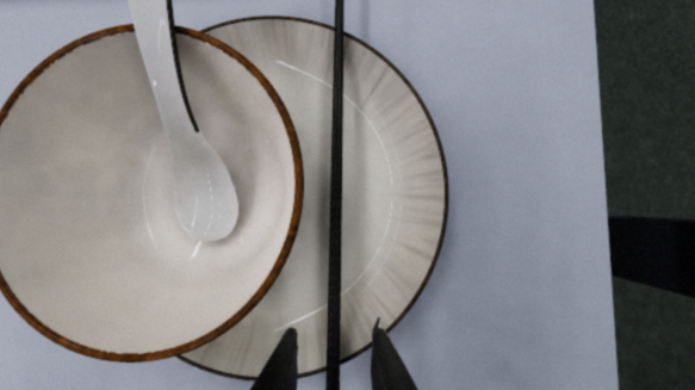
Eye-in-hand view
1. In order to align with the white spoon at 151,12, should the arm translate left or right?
Left.
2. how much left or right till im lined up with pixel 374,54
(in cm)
It's 1.7 cm right.
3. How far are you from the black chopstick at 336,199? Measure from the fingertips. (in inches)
The fingertips are 2.2 in from the black chopstick at 336,199.
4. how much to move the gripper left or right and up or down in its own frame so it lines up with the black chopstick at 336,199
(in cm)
The sideways and vertical offset from the gripper's axis to the black chopstick at 336,199 is 0.1 cm left and 3.6 cm up.
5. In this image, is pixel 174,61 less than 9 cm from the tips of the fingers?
nope
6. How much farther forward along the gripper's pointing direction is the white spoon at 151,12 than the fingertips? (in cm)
Looks like 3.1 cm.
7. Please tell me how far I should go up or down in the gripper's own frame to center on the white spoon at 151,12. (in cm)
In the end effector's frame, the vertical correction needed to align with the white spoon at 151,12 is 10.8 cm up.
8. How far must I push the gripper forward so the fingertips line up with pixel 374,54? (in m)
Around 0.082 m to go.
